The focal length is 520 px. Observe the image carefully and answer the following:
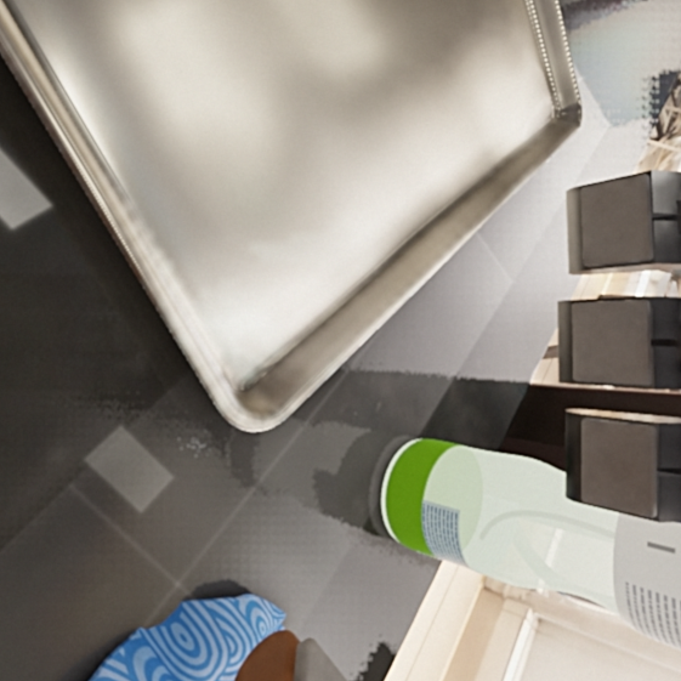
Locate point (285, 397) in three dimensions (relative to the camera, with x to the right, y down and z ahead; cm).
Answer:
(-3.0, 3.1, 29.3)

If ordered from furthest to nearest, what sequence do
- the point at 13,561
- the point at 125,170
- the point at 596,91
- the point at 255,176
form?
the point at 596,91, the point at 255,176, the point at 125,170, the point at 13,561

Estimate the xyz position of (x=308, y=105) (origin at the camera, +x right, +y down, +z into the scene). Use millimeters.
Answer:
(-20, -155, 329)

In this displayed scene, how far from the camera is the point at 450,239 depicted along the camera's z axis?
40.6cm

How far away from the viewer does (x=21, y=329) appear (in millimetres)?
224

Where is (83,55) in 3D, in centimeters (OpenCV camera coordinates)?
(-12.0, -13.3, 23.4)

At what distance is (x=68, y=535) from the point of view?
0.787ft

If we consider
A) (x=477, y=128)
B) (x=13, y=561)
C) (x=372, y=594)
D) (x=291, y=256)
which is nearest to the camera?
(x=13, y=561)

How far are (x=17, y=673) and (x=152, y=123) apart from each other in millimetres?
254

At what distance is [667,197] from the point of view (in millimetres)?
151

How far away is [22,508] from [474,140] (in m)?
0.44

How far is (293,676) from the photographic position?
0.10 meters

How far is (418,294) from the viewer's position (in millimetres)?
415

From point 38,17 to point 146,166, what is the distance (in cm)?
7.4

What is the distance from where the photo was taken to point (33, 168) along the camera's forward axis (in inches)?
8.81

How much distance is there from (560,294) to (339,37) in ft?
1.32

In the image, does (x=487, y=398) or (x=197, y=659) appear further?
(x=487, y=398)

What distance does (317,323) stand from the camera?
33.5 cm

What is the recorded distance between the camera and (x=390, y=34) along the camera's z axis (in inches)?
15.12

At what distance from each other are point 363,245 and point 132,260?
0.587 ft

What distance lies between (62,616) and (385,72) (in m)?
0.39

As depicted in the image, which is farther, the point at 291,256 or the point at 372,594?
the point at 372,594

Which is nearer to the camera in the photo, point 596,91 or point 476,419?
point 476,419
